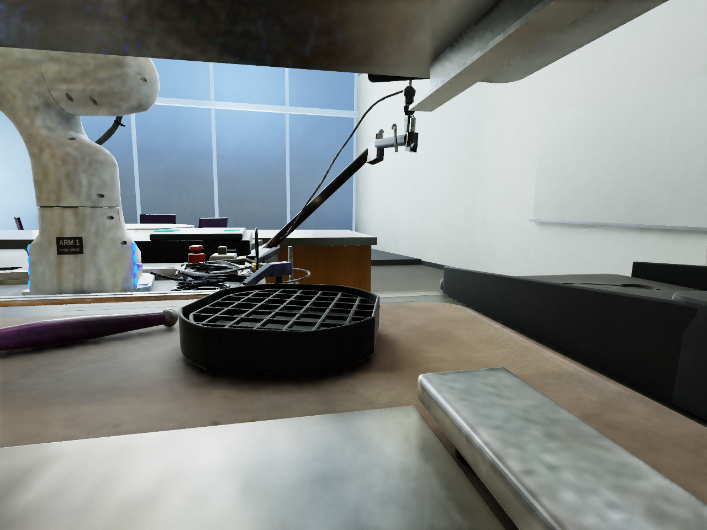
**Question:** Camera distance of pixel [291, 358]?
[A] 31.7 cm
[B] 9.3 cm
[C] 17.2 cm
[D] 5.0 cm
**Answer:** C

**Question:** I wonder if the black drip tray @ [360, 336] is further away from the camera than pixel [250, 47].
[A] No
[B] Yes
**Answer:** B

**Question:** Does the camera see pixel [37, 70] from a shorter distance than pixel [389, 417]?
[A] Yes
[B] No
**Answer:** B

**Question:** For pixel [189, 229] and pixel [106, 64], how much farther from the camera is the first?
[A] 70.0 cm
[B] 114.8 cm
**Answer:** A

